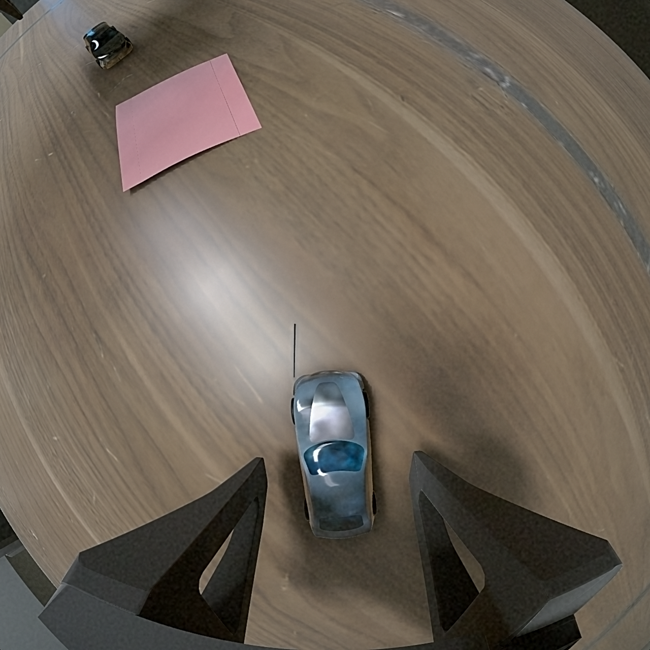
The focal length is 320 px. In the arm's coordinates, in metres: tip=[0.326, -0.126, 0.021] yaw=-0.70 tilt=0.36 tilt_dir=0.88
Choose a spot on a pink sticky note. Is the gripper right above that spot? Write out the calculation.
Pink sticky note: at (182, 102)
Going straight down, the gripper lands at: (337, 457)
Error right in the picture ~ -0.083 m
Error up in the picture ~ 0.177 m
Picture right, in the arm's axes = (cos(yaw), sin(yaw)) = (cos(-0.70), sin(-0.70)) = (0.765, -0.644)
Picture up, in the arm's axes = (-sin(yaw), cos(yaw)) = (0.644, 0.765)
Move = error right * picture right + error up * picture up = -0.083 * (0.765, -0.644) + 0.177 * (0.644, 0.765) = (0.050, 0.189) m
Goal = tip + move = (0.326, -0.126) + (0.050, 0.189) = (0.376, 0.063) m
Distance to move = sqrt(0.050**2 + 0.189**2) = 0.196 m
Lined up (within 0.02 m)? 0.196 >= 0.02, so no
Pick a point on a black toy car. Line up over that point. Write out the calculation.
Black toy car: at (106, 44)
Going straight down, the gripper lands at: (337, 457)
Error right in the picture ~ -0.164 m
Error up in the picture ~ 0.262 m
Picture right, in the arm's axes = (cos(yaw), sin(yaw)) = (cos(-0.70), sin(-0.70)) = (0.765, -0.644)
Picture up, in the arm's axes = (-sin(yaw), cos(yaw)) = (0.644, 0.765)
Move = error right * picture right + error up * picture up = -0.164 * (0.765, -0.644) + 0.262 * (0.644, 0.765) = (0.043, 0.306) m
Goal = tip + move = (0.326, -0.126) + (0.043, 0.306) = (0.369, 0.180) m
Distance to move = sqrt(0.043**2 + 0.306**2) = 0.309 m
Lined up already (within 0.02 m)? 0.309 >= 0.02, so no
